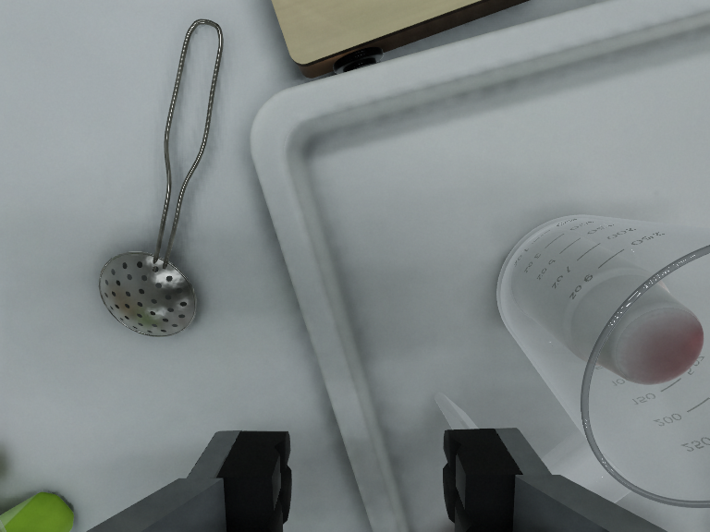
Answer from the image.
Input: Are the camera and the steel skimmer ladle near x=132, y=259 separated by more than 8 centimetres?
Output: yes
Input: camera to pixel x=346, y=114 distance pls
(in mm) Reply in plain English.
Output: The z-distance from the camera to pixel x=346, y=114 is 155 millimetres.
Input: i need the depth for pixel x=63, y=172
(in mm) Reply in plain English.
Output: In camera coordinates, pixel x=63, y=172 has a depth of 184 millimetres.
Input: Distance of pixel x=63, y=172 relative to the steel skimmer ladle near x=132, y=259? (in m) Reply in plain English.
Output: Measured in 3D, the distance from the steel skimmer ladle near x=132, y=259 to pixel x=63, y=172 is 0.051 metres.
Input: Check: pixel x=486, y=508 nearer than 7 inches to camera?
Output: yes
